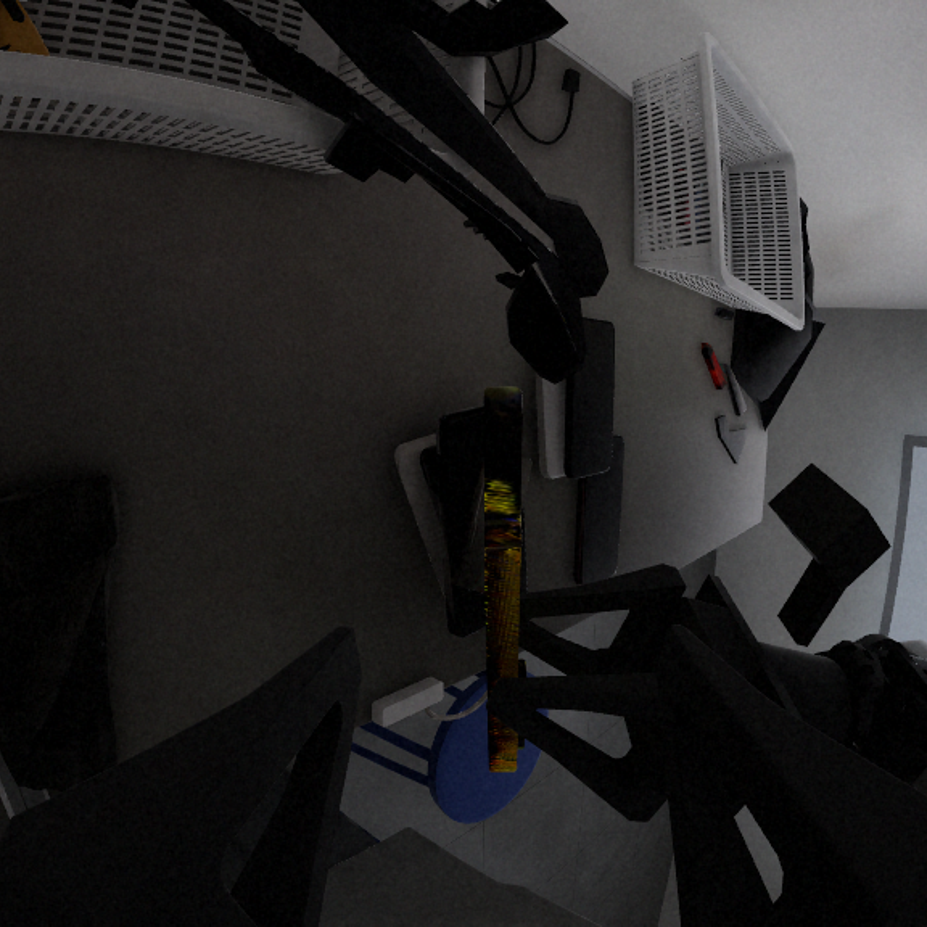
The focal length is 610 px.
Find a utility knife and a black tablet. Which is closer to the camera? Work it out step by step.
Utility knife: at (504, 528), depth ≈ 17.6 cm
Black tablet: at (465, 467), depth ≈ 41.5 cm
Depths: 17.6 < 41.5
Closer to the camera: utility knife
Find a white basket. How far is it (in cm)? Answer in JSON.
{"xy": [197, 118], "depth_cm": 18.7}
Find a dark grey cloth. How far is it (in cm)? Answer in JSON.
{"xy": [53, 679], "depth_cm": 22.7}
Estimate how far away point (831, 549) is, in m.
0.19
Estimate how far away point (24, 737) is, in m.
0.21
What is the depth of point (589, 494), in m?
0.60
